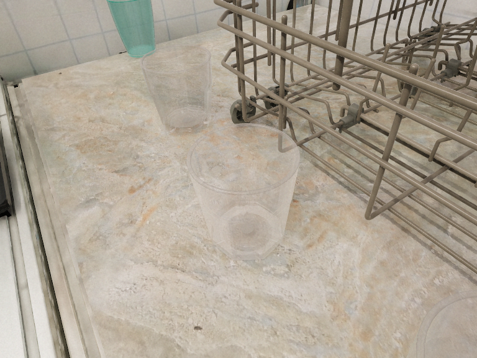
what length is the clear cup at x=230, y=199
About 11.1 centimeters.
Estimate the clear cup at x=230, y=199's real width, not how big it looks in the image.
About 7.5 centimeters.
